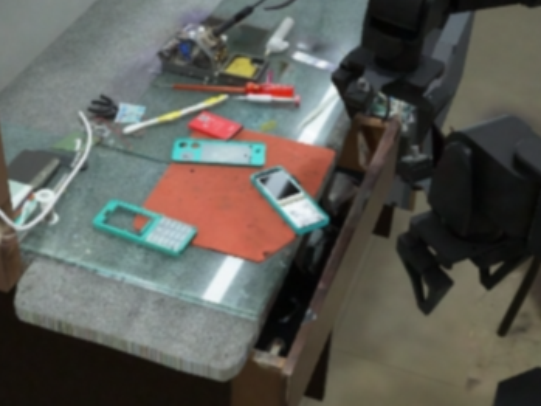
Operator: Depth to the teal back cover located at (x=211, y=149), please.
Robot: roughly 1.32 metres
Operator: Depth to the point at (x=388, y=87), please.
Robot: roughly 1.13 metres
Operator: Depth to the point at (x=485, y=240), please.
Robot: roughly 0.88 metres
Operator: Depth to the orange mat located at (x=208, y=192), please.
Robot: roughly 1.25 metres
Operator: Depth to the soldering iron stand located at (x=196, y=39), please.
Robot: roughly 1.44 metres
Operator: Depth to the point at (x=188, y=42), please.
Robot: roughly 1.45 metres
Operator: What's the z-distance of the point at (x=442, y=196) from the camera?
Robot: roughly 0.86 metres
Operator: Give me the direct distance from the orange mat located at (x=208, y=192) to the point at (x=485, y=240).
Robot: roughly 0.47 metres
